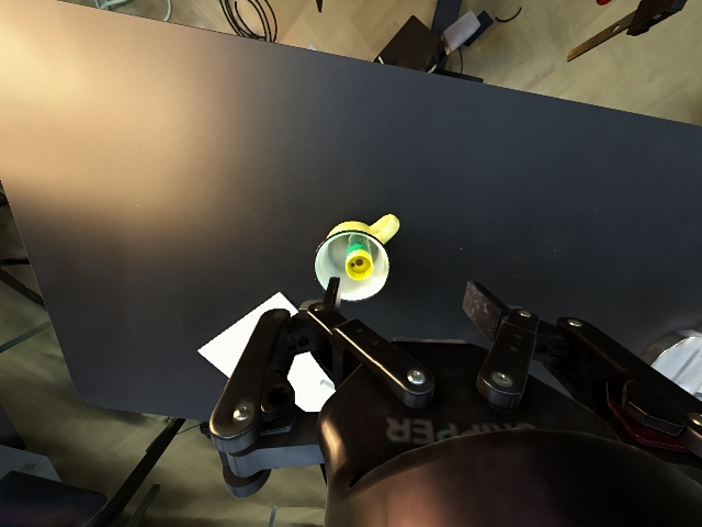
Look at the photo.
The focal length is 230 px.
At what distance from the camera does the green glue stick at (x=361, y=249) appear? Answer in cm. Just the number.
26

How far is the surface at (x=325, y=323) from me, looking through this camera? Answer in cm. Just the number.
10

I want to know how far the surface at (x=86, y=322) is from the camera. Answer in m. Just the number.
0.43

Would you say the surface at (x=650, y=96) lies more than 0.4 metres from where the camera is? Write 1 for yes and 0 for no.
1

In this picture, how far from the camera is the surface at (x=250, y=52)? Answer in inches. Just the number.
11

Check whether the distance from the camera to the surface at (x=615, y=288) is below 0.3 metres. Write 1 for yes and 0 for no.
0

